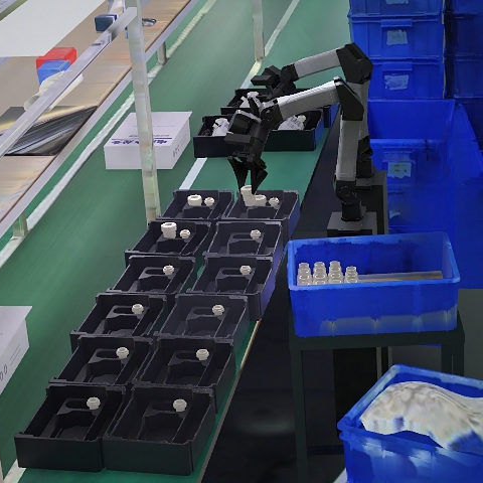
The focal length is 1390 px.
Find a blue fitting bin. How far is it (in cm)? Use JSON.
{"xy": [382, 311], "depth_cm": 392.1}
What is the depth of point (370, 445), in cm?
316.5
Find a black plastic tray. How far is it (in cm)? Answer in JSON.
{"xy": [224, 244], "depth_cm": 422.8}
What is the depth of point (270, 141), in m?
4.988
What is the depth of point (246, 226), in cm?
419.7
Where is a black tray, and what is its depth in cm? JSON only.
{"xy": [59, 426], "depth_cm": 328.8}
